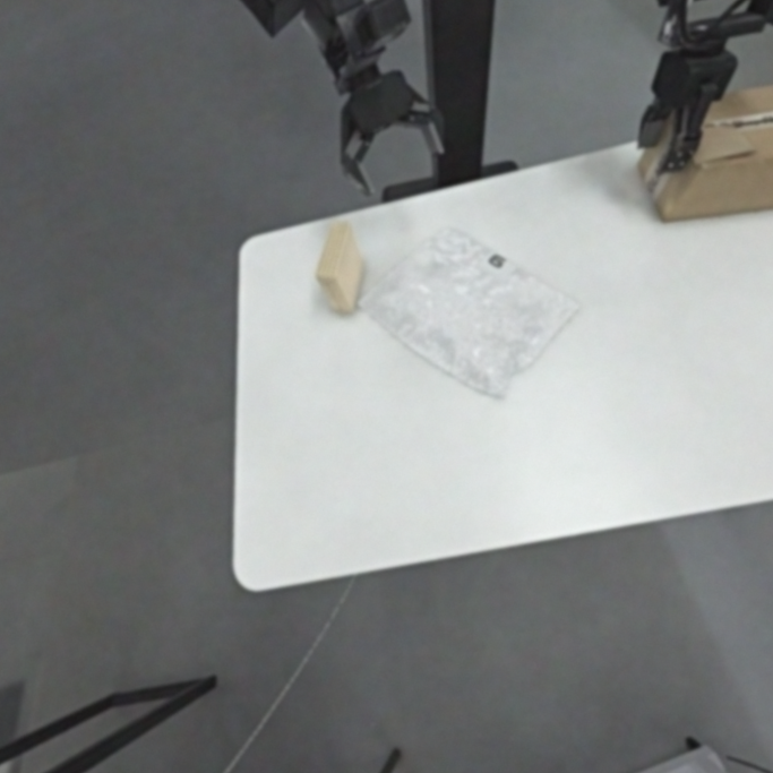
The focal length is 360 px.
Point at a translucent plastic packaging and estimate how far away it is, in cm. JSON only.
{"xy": [456, 314], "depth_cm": 56.5}
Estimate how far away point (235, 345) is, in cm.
159.0
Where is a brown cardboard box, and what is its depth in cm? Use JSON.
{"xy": [735, 157], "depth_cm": 48.3}
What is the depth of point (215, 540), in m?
1.261
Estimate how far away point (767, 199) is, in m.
0.539
